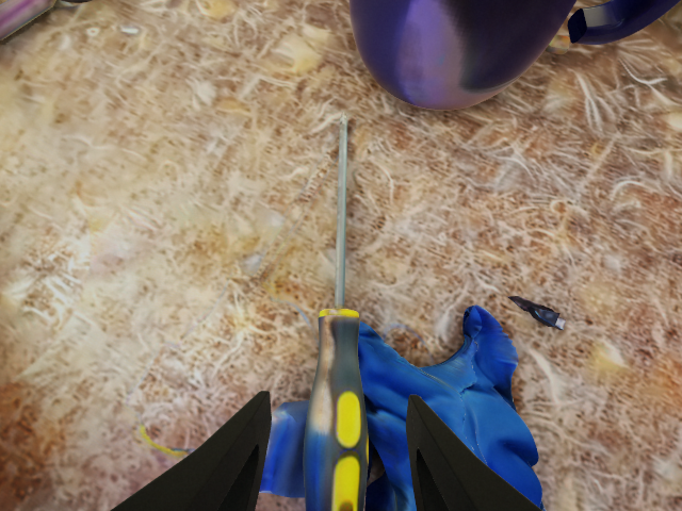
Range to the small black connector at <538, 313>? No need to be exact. The small black connector at <538, 313> lies at roughly 20 cm from the camera.
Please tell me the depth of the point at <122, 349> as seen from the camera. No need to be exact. Relative to the camera, the point at <122, 349> sits at a depth of 20 cm.
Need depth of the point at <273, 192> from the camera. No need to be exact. From where the picture was taken, the point at <273, 192> is about 22 cm away.
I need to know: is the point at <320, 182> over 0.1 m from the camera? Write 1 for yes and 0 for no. 1
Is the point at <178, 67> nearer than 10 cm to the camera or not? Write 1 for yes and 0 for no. 0
